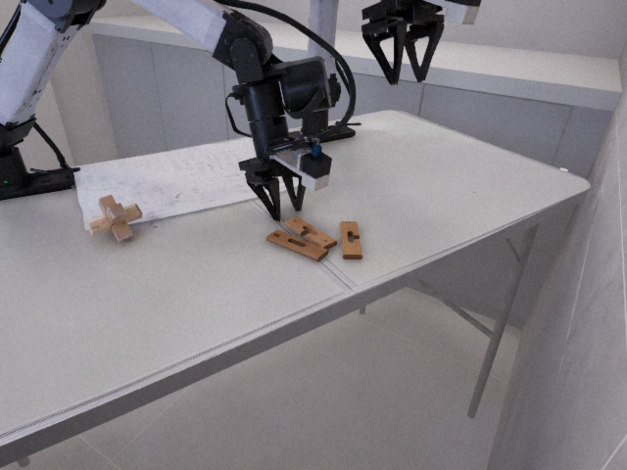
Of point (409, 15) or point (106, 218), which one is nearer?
point (409, 15)

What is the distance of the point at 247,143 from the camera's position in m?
0.962

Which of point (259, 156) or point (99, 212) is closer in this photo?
point (259, 156)

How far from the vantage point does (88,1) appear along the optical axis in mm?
568

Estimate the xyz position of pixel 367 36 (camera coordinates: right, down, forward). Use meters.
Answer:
(0.076, -0.276, 0.581)

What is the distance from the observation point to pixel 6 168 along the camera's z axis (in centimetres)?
69.6

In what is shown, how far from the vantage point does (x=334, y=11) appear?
0.817 metres

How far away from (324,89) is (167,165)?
41.8 cm

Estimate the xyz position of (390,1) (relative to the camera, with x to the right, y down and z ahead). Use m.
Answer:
(0.098, -0.297, 0.531)

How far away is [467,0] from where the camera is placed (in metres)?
0.493

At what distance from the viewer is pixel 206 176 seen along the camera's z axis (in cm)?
81.0

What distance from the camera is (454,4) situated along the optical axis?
1.654 feet

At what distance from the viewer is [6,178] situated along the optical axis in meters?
0.702

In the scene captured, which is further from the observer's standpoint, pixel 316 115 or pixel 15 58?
pixel 316 115

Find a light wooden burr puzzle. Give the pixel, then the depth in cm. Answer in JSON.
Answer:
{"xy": [112, 218], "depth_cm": 58.6}

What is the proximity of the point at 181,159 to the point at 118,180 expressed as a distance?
0.144 m

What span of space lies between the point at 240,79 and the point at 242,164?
4.87 inches

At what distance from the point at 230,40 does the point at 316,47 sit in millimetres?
344
